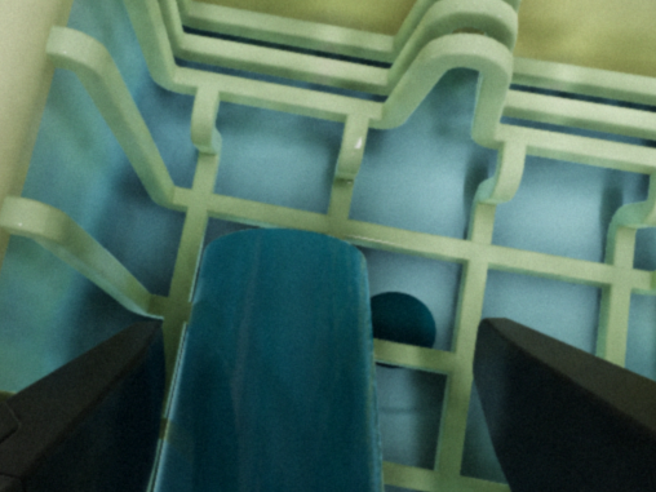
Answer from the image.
nearer the camera? the point at (160, 377) or the point at (469, 165)
the point at (160, 377)
What margin of depth does the point at (548, 193) have over the point at (203, 420)? Roughly is fine.
6 centimetres
Say the depth of the point at (25, 168). Roughly is fine.
9 centimetres
Would you say the point at (23, 168) sits under 16 centimetres away from the camera? True or false?
true
What depth does the camera see the point at (270, 367) at? Roughly is fine.
11 centimetres
how far away is the point at (203, 420) from the point at (23, 168)
Roughly is fine.
5 centimetres
